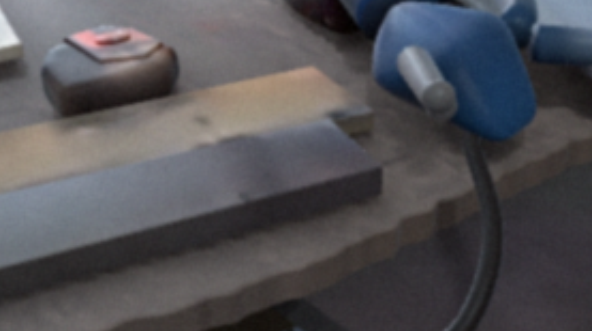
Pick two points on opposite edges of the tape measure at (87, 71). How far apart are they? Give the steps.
Real span ≈ 8.5 cm
Edge pixels: (40, 81), (174, 53)
Span in the image = √((174 − 40)² + (81 − 53)²) = 137 px
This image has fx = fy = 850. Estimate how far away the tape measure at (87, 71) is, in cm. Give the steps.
Distance = focal length × real span ÷ span in the image = 850 × 8.5 ÷ 137 = 52.7 cm
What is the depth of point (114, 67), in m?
0.522
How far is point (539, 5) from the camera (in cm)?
55.1
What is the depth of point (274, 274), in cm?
37.9
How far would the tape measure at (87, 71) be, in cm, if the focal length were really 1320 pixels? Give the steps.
Distance = focal length × real span ÷ span in the image = 1320 × 8.5 ÷ 137 = 81.9 cm
